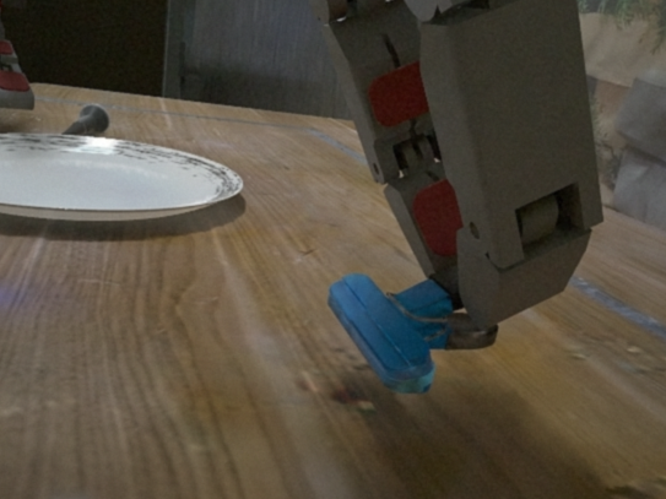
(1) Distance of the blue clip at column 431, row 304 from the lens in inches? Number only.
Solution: 9.3
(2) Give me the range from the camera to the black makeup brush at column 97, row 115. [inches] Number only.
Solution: 28.6
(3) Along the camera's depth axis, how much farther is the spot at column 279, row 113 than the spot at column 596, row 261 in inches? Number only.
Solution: 28.4
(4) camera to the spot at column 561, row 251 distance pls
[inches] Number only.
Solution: 7.6
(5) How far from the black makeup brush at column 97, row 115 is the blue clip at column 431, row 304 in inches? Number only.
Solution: 24.0
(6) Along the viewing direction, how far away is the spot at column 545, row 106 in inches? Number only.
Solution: 6.4
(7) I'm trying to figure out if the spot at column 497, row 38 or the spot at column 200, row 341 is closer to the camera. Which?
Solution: spot at column 497, row 38
